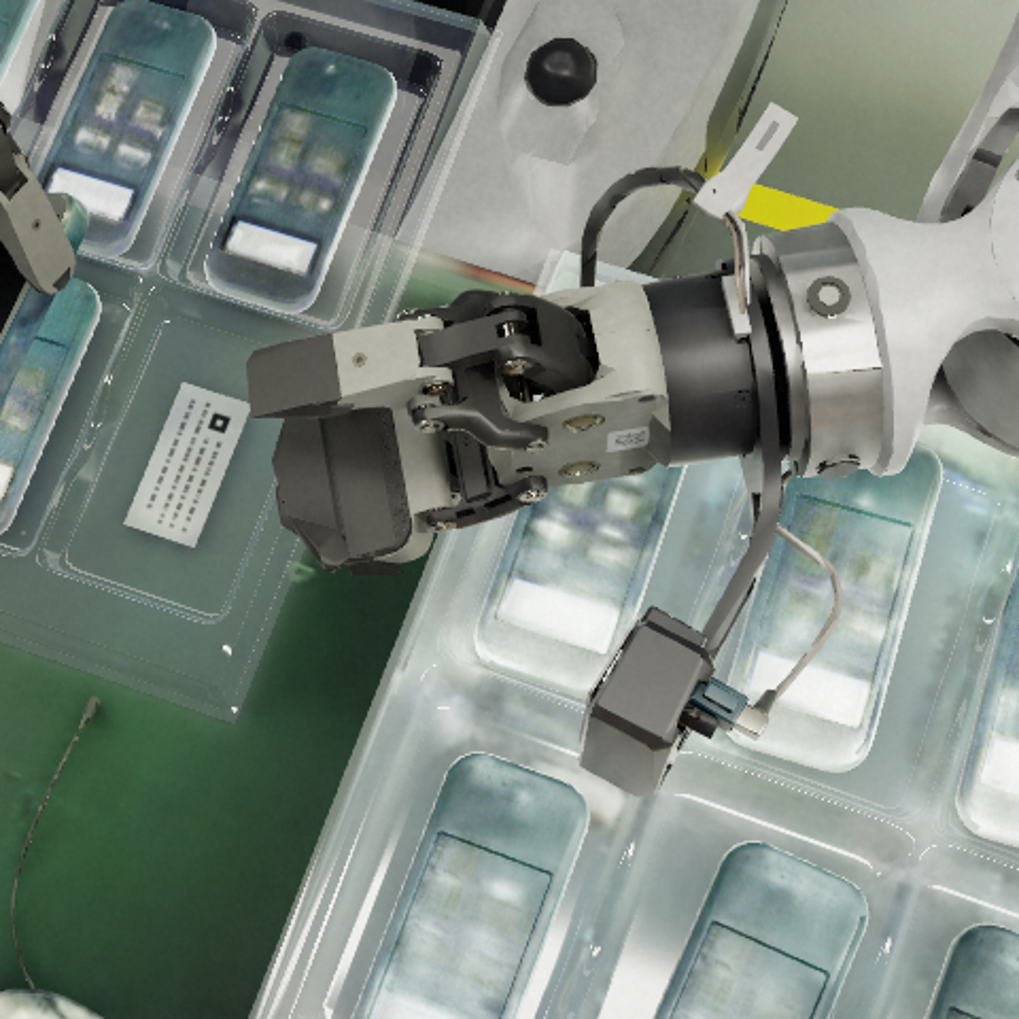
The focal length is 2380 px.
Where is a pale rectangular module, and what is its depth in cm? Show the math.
Pixel: (476, 845)
Endpoints: (405, 879), (549, 934)
Apparent size = √((549 - 405)² + (934 - 879)²) = 154 px
Physical size ≈ 5.3 cm
Distance from the camera = focal length · physical size / apparent size = 2380 · 5.3 / 154 = 81.9 cm
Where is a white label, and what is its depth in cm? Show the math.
Pixel: (196, 480)
Endpoints: (159, 535), (216, 392)
Apparent size = √((216 - 159)² + (535 - 392)²) = 154 px
Physical size ≈ 7.1 cm
Distance from the camera = focal length · physical size / apparent size = 2380 · 7.1 / 154 = 109.7 cm
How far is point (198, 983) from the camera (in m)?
0.98
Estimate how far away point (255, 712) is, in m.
1.02
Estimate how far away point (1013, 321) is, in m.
0.68
